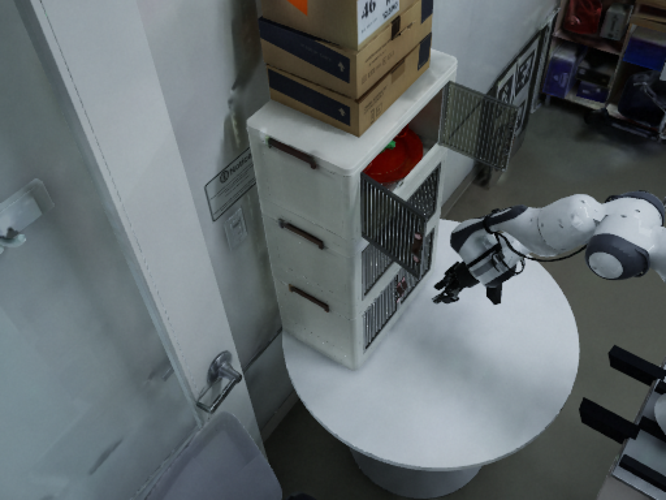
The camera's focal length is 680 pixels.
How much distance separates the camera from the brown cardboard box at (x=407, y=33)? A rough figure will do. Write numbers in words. one hundred forty-seven centimetres
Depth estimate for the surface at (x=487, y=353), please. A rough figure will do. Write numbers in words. two hundred seven centimetres
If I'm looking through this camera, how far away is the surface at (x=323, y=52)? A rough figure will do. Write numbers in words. one hundred thirty-eight centimetres
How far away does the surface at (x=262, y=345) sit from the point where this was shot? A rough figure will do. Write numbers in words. two hundred twenty-seven centimetres
